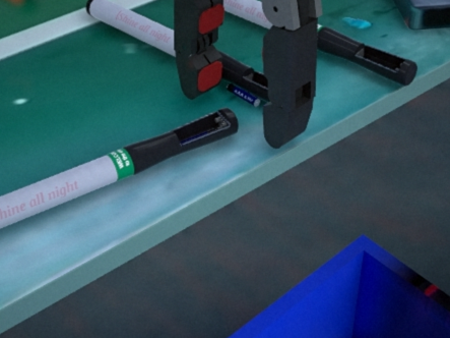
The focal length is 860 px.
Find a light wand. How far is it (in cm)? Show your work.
Location: (12, 211)
Edges: (74, 168), (85, 194)
Size in pixels = √((85 - 74)² + (194 - 168)²) = 28 px
Actual size ≈ 2.7 cm
Depth = focal length × actual size / size in pixels = 860 × 2.7 / 28 = 82.9 cm
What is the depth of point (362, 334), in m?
1.508
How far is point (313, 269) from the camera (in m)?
1.796
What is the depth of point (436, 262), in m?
1.812
